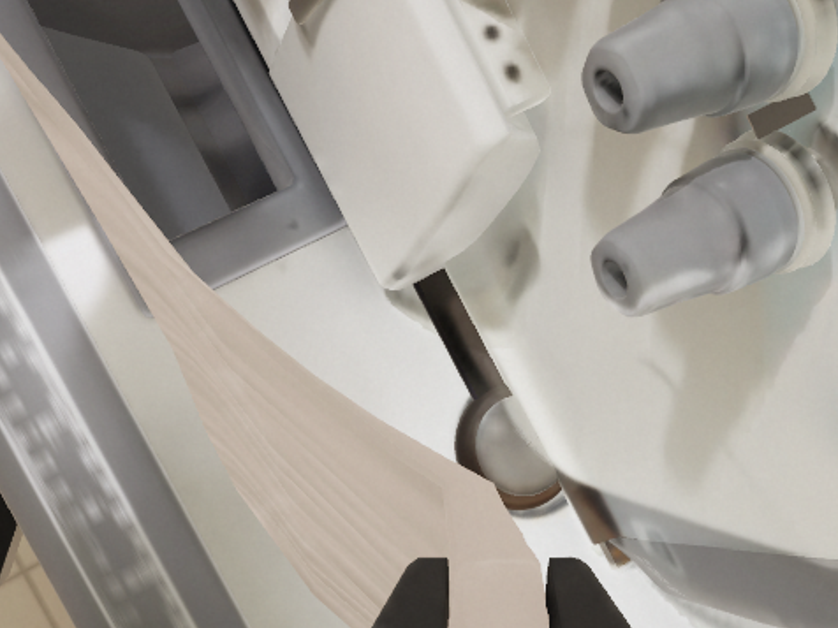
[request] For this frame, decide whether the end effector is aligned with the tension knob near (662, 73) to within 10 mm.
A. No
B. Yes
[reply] A.
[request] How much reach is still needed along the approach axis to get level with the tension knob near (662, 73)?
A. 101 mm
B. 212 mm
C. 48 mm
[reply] A.
